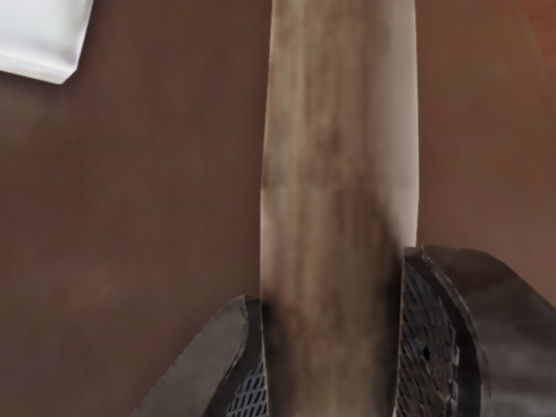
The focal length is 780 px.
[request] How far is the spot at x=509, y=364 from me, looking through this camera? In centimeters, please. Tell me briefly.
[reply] The camera is 8.4 cm from the spot at x=509, y=364.
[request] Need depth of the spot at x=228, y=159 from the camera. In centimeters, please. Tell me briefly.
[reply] Depth: 16.5 cm.
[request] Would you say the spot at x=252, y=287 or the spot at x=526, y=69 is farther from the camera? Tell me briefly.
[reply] the spot at x=526, y=69
